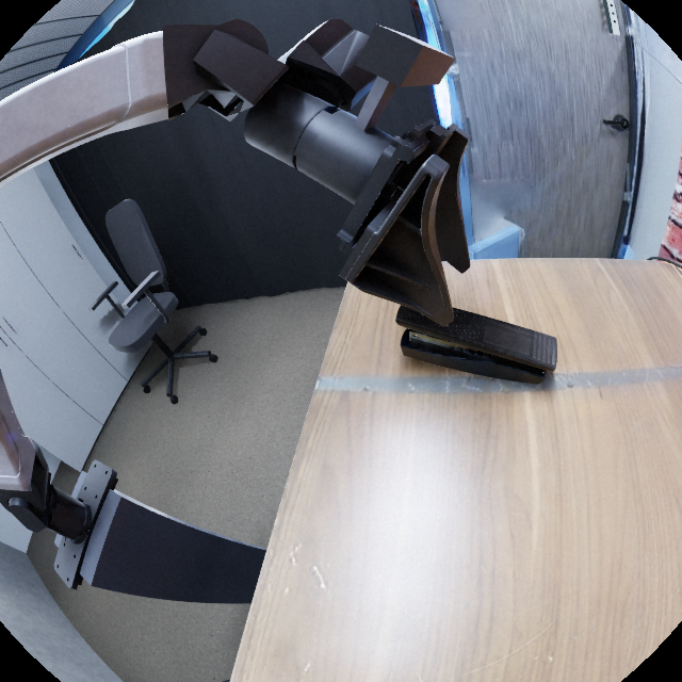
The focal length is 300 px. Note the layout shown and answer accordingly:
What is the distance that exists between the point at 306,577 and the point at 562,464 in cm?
22.9

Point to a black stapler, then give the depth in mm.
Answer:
(478,336), 246 mm

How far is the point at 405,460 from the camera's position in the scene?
24.3 cm

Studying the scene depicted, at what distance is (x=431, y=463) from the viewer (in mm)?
235

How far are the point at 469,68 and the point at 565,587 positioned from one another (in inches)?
65.06

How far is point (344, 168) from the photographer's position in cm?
17.0

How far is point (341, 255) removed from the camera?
1.783 meters

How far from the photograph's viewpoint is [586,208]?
1.199 meters

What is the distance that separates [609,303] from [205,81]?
0.460 metres

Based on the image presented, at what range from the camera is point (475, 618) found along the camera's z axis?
0.135 m

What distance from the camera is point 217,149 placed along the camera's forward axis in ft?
4.456

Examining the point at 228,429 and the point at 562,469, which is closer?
the point at 562,469

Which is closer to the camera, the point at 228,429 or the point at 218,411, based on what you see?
the point at 228,429

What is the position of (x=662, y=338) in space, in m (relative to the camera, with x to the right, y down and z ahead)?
(0.383, -0.003, 0.216)

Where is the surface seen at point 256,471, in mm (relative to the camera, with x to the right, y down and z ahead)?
(-372, 573, 1217)

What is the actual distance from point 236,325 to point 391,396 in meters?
1.913

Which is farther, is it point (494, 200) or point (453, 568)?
point (494, 200)

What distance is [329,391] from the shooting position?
31.8cm
